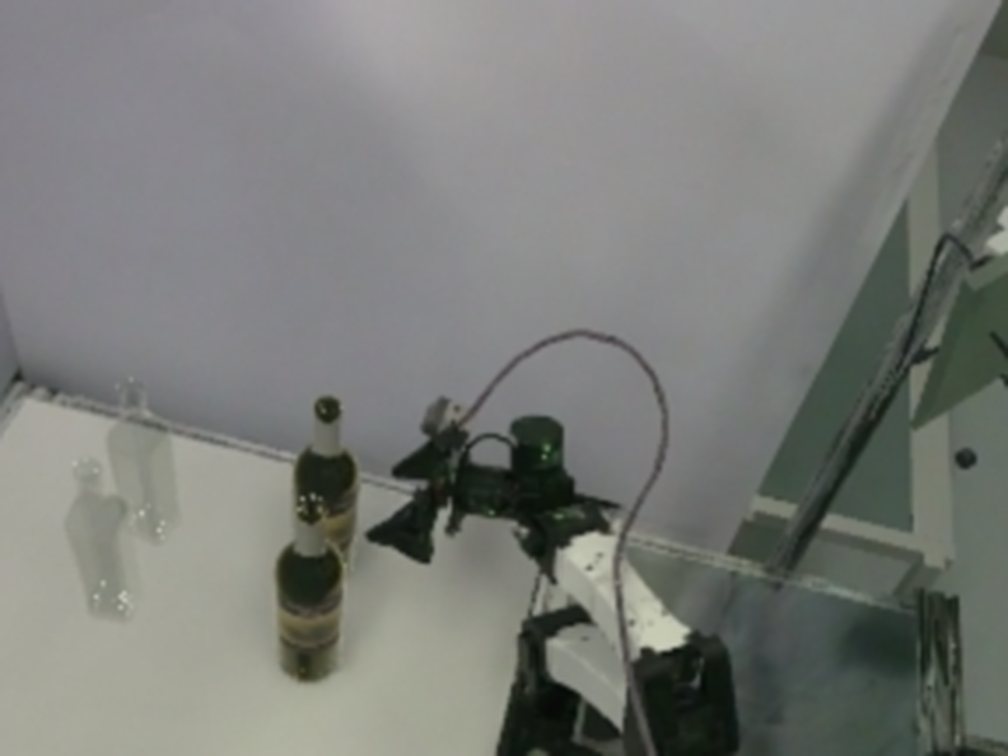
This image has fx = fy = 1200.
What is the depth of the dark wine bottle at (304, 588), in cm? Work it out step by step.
Actual size: about 7.4 cm
Edge pixels: (273, 588), (345, 588)
Size in the image = 345 - 273 = 72 px
Depth = focal length * actual size / size in the image = 1200 * 7.4 / 72 = 123.3 cm
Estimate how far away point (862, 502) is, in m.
1.707
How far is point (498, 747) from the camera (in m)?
1.376
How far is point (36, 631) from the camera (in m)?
1.364
